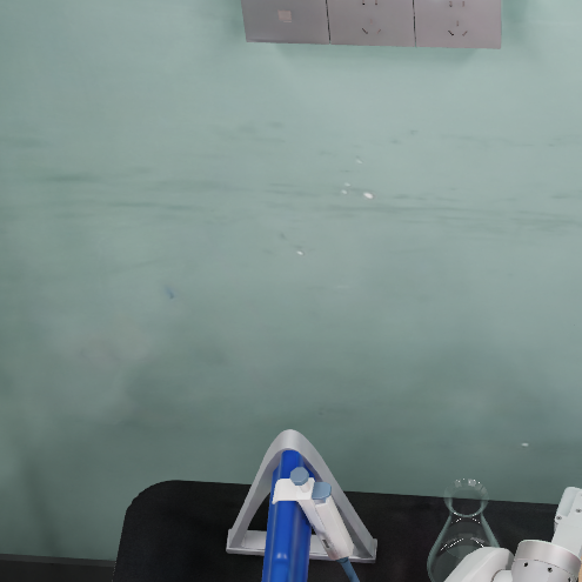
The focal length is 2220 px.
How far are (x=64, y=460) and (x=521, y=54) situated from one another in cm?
103.6

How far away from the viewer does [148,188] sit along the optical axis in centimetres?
255.0

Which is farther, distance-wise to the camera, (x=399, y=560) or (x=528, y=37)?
(x=399, y=560)

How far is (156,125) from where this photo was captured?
8.066 ft

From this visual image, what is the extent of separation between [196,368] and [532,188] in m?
0.568

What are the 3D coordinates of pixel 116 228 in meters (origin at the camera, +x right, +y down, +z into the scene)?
(-0.205, -0.073, 2.616)

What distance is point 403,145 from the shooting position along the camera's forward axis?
244.0 cm

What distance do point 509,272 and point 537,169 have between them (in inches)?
7.45

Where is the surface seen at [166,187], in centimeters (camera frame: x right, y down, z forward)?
(-14.3, -11.8, 254.4)

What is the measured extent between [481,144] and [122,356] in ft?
2.075

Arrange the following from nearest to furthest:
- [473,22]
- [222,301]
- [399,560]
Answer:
[473,22] < [399,560] < [222,301]

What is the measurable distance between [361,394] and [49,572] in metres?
0.684

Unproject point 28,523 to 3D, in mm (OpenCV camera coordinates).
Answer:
(-376, 334, 3191)

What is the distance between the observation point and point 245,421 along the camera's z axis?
2.917 meters

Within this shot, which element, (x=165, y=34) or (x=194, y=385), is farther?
(x=194, y=385)

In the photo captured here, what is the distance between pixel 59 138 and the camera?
2495mm

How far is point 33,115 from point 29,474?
0.764 meters

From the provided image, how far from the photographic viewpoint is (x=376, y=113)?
2403 millimetres

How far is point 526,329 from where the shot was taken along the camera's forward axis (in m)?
2.688

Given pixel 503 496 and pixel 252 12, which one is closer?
pixel 252 12

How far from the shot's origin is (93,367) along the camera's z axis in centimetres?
285.4

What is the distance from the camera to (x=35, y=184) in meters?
2.565

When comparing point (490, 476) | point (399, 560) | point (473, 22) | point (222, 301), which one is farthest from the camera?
point (490, 476)
